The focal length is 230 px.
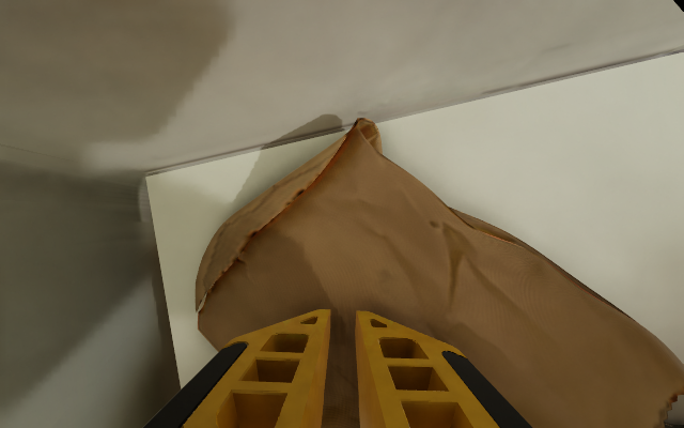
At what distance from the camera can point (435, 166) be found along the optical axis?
0.411ft

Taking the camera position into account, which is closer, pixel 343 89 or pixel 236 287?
pixel 343 89

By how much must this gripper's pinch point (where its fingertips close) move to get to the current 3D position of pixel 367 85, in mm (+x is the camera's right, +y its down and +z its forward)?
(10, -94, 2)

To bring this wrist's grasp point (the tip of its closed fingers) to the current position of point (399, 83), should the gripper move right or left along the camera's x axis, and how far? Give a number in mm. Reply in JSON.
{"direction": "right", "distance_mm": 24}

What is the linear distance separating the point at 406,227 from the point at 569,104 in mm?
119

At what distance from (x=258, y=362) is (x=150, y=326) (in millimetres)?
139

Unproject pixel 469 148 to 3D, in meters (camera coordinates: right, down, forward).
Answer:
(0.069, -0.036, 0.125)

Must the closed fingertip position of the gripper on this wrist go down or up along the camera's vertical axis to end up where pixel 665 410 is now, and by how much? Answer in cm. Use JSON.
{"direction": "down", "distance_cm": 2.4}

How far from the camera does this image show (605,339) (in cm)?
8.0

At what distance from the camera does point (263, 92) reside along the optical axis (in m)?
0.083

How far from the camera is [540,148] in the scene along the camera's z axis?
0.124 metres

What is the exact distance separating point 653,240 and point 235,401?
199 millimetres

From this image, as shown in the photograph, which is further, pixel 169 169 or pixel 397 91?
pixel 169 169

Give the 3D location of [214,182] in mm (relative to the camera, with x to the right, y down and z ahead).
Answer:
(-71, -18, 129)

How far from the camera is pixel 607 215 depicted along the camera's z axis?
0.121m

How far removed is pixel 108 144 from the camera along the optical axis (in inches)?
3.71

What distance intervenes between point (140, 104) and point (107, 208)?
10.0cm

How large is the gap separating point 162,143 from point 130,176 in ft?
0.154

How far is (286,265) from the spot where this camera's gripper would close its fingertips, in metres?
0.038

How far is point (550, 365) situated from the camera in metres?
0.082

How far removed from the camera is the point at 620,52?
113mm

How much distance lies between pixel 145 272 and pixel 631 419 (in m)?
0.241

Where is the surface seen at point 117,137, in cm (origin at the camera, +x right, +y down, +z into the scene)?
(-8.8, -3.0, 9.1)

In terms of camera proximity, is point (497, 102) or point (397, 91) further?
point (497, 102)

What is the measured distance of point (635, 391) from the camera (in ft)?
0.259
